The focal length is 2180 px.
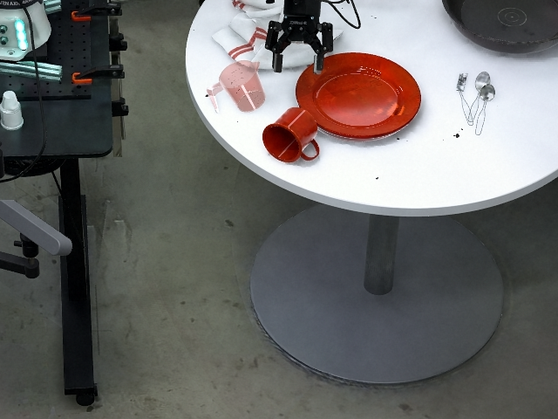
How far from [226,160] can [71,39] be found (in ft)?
3.303

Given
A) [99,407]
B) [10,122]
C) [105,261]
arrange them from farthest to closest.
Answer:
[105,261], [99,407], [10,122]

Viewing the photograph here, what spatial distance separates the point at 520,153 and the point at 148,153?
1.322m

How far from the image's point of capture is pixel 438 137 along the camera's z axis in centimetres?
449.6

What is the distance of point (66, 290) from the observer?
5.060m

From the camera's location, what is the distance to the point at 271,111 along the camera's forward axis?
14.885 feet

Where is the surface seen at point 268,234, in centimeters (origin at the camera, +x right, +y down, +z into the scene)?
(-2.7, 6.0, 531.5)

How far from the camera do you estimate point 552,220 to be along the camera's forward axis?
538.0 centimetres

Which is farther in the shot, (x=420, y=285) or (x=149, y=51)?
(x=149, y=51)

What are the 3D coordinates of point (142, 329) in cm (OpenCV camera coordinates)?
(-31.7, 27.9, 508.1)

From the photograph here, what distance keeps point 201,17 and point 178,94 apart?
93.5 cm

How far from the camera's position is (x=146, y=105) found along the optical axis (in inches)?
221.82

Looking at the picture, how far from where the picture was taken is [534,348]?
5.077m

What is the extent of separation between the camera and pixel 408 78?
4580 millimetres

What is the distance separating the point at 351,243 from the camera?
5265 millimetres

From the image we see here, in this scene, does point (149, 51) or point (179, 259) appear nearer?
point (179, 259)

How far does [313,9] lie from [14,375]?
1.187 metres
